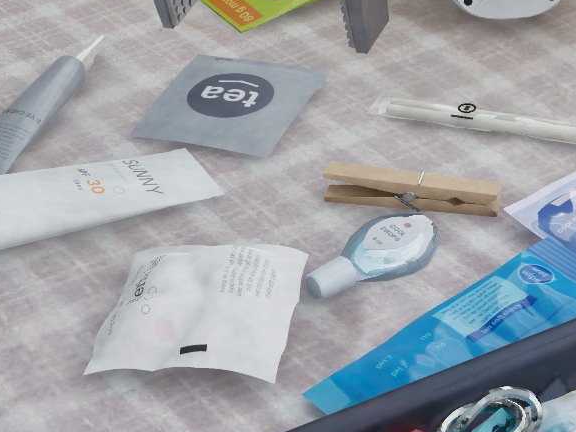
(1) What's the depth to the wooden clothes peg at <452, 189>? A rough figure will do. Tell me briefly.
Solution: Roughly 84 cm.
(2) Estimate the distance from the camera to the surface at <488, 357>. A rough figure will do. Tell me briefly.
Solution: Roughly 69 cm.
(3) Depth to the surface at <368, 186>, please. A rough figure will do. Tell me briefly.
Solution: It's about 85 cm away.
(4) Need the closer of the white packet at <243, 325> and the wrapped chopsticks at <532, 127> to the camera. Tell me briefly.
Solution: The white packet is the nearer one.
